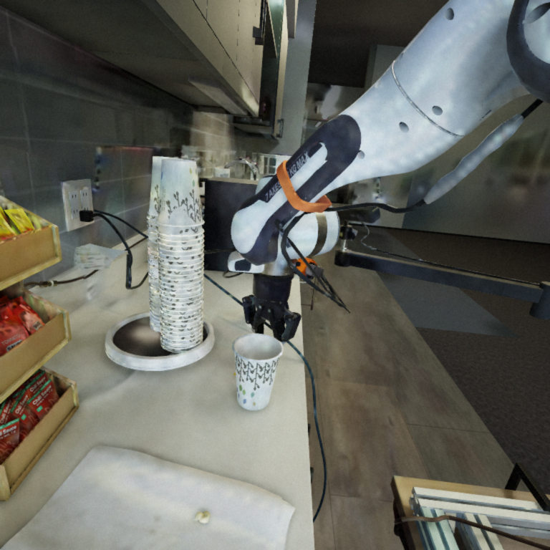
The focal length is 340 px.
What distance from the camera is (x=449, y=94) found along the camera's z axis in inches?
12.07

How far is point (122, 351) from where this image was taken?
0.668 meters

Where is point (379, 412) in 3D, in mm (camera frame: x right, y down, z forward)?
(580, 768, 1885)

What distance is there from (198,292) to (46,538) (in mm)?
413

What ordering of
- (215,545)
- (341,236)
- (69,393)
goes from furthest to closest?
(341,236) > (69,393) > (215,545)

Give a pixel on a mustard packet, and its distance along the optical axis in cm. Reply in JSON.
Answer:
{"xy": [26, 227], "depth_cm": 43.1}

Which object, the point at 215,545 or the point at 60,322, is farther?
the point at 60,322

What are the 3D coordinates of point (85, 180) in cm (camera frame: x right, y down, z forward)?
(-49.3, -24.7, 88.1)

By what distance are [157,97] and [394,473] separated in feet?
6.119

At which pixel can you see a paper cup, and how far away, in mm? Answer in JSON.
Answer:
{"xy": [256, 371], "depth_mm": 560}

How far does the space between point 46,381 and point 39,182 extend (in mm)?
444

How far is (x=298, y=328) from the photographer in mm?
904

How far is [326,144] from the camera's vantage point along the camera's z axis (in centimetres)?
37.2

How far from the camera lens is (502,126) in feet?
0.898

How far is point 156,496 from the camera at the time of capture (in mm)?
433

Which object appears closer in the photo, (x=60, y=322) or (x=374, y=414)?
(x=60, y=322)

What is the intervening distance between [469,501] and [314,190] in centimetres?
59.0

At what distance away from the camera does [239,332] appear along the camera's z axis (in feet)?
2.797

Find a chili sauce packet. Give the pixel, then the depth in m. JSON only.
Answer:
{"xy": [45, 398], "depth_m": 0.496}

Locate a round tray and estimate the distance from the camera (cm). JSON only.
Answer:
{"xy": [132, 340], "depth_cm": 72.8}

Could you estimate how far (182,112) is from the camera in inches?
62.64
